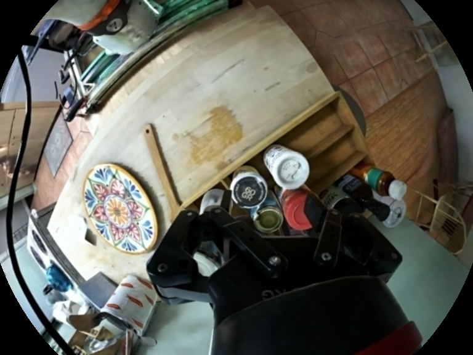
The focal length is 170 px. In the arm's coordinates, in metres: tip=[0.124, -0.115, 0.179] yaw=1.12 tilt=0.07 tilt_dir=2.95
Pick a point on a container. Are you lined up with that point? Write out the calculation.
Container: pixel (297, 174)
Where the gripper would land: (256, 164)
Error right in the picture ~ 0.045 m
Error up in the picture ~ 0.012 m (measured in the arm's xy plane; from this camera angle, the point appears below the landing spot)
Picture right, in the arm's axes = (cos(yaw), sin(yaw)) = (cos(1.12), sin(1.12)) = (0.436, 0.900)
Picture up, in the arm's axes = (-sin(yaw), cos(yaw)) = (-0.900, 0.436)
Move = error right * picture right + error up * picture up = 0.045 * (0.436, 0.900) + 0.012 * (-0.900, 0.436) = (0.009, 0.046) m
Goal = tip + move = (0.124, -0.115) + (0.009, 0.046) = (0.133, -0.069) m
Length of the move = sqrt(0.009**2 + 0.046**2) = 0.047 m
Lined up (within 0.02 m)? 0.047 >= 0.02, so no
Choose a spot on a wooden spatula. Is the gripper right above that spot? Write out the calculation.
Wooden spatula: pixel (155, 151)
Where the gripper would land: (256, 164)
Error right in the picture ~ -0.206 m
Error up in the picture ~ 0.019 m
Picture right, in the arm's axes = (cos(yaw), sin(yaw)) = (cos(1.12), sin(1.12)) = (0.436, 0.900)
Picture up, in the arm's axes = (-sin(yaw), cos(yaw)) = (-0.900, 0.436)
Move = error right * picture right + error up * picture up = -0.206 * (0.436, 0.900) + 0.019 * (-0.900, 0.436) = (-0.107, -0.177) m
Goal = tip + move = (0.124, -0.115) + (-0.107, -0.177) = (0.017, -0.292) m
Length of the move = sqrt((-0.107)**2 + (-0.177)**2) = 0.207 m
Lined up (within 0.02 m)? 0.207 >= 0.02, so no
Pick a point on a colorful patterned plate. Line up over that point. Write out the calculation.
Colorful patterned plate: pixel (124, 219)
Where the gripper would land: (256, 164)
Error right in the picture ~ -0.328 m
Error up in the picture ~ -0.155 m
Picture right, in the arm's axes = (cos(yaw), sin(yaw)) = (cos(1.12), sin(1.12)) = (0.436, 0.900)
Picture up, in the arm's axes = (-sin(yaw), cos(yaw)) = (-0.900, 0.436)
Move = error right * picture right + error up * picture up = -0.328 * (0.436, 0.900) + (-0.155) * (-0.900, 0.436) = (-0.004, -0.363) m
Goal = tip + move = (0.124, -0.115) + (-0.004, -0.363) = (0.120, -0.478) m
Length of the move = sqrt((-0.004)**2 + (-0.363)**2) = 0.363 m
Lined up before moving (within 0.02 m)? 0.363 >= 0.02, so no
